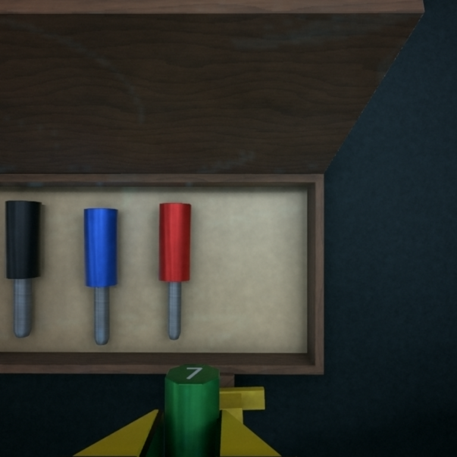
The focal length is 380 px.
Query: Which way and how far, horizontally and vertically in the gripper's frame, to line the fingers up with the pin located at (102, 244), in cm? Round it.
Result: Left: 6 centimeters / up: 6 centimeters.
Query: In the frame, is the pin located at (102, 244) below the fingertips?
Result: No.
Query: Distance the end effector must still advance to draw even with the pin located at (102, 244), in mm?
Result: 78 millimeters.
